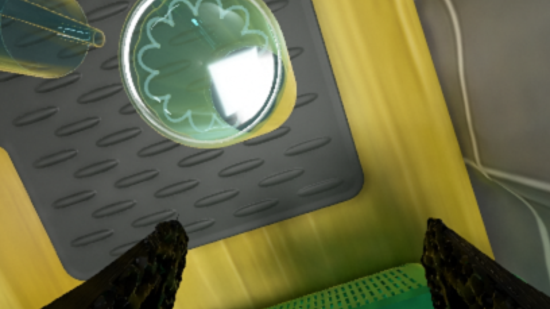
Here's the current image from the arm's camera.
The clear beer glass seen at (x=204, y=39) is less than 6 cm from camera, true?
No
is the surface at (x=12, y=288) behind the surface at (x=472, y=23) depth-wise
Yes
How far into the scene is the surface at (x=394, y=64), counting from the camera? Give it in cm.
Roughly 25.3 cm
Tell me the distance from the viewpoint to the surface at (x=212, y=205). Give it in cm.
Roughly 28.1 cm
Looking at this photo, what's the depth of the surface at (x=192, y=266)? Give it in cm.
Roughly 29.4 cm
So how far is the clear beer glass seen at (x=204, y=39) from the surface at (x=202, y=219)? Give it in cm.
Roughly 19.4 cm
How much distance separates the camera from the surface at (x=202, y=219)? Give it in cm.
Roughly 28.3 cm
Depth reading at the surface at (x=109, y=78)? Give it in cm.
Roughly 27.4 cm
